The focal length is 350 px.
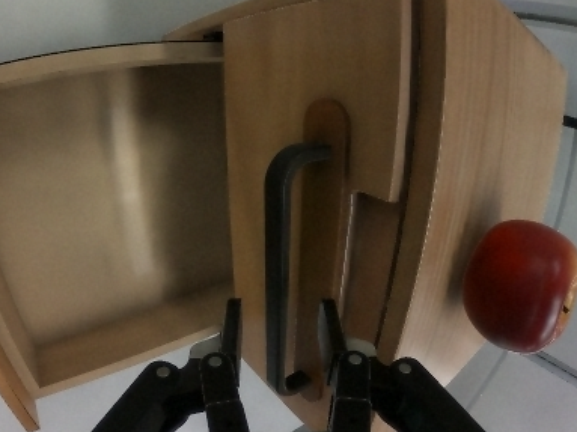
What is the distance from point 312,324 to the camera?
210mm

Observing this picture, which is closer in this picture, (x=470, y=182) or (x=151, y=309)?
(x=470, y=182)

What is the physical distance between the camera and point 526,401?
0.819m

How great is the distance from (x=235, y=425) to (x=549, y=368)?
124.7 cm

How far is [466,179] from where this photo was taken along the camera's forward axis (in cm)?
16.1

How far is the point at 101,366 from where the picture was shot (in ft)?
0.909

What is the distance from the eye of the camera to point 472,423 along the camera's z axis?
89 mm

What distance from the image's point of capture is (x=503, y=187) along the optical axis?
0.211m

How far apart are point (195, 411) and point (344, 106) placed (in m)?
0.146

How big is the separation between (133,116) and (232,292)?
23.0 centimetres

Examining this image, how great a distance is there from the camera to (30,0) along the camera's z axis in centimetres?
23.8

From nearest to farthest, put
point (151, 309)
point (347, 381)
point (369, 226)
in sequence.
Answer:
1. point (347, 381)
2. point (369, 226)
3. point (151, 309)

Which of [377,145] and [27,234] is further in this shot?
[27,234]

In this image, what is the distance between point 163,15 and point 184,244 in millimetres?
266

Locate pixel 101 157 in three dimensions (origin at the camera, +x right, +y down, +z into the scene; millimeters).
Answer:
(-172, -57, 289)

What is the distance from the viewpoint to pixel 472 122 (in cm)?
14.8

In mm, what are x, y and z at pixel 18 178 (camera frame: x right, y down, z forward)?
(-236, -38, 242)
